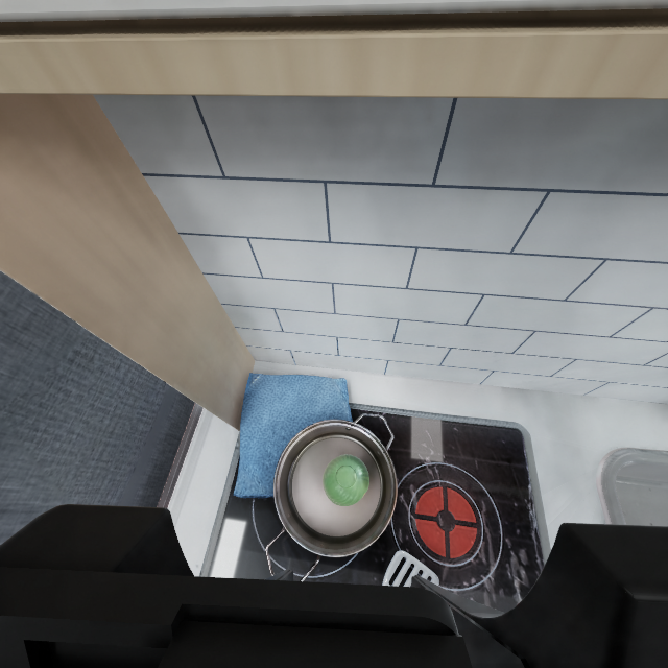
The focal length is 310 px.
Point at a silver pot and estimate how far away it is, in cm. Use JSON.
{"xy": [305, 505], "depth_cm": 26.4}
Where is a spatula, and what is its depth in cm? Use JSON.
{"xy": [397, 556], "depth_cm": 23.6}
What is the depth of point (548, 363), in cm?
26.4
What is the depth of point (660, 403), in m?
0.302
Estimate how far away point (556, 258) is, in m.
0.164
